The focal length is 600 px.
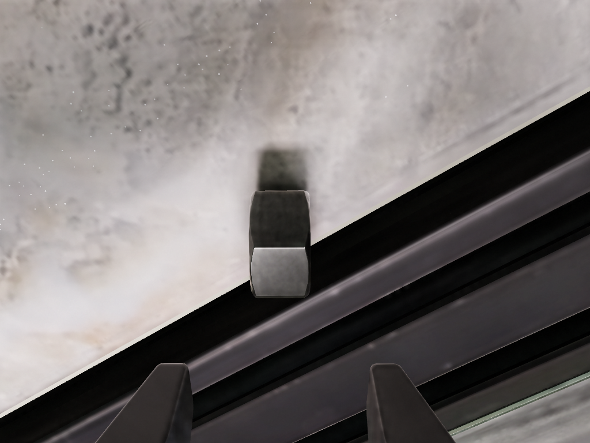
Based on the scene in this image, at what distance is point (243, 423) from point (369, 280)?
0.184 feet

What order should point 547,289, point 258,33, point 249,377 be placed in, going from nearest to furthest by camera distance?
point 258,33 → point 547,289 → point 249,377

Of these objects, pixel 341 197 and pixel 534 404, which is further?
pixel 534 404

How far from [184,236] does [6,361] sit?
61 mm

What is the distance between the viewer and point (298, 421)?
0.528ft

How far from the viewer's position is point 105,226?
0.433 feet

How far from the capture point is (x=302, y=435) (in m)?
0.163

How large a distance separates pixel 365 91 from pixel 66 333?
0.301ft

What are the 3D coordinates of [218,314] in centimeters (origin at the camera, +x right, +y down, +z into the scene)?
(-2.1, 2.6, 17.0)

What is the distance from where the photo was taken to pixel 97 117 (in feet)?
0.391

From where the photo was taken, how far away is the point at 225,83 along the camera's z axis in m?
0.116

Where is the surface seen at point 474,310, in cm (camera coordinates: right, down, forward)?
(4.2, 2.1, 14.2)

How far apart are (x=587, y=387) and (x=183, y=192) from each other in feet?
0.365

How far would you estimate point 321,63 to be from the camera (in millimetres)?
114

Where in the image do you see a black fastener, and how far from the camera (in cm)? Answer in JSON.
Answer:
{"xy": [268, 234], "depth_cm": 11.1}

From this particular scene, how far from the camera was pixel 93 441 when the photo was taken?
16.4 centimetres

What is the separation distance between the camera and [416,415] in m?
0.076
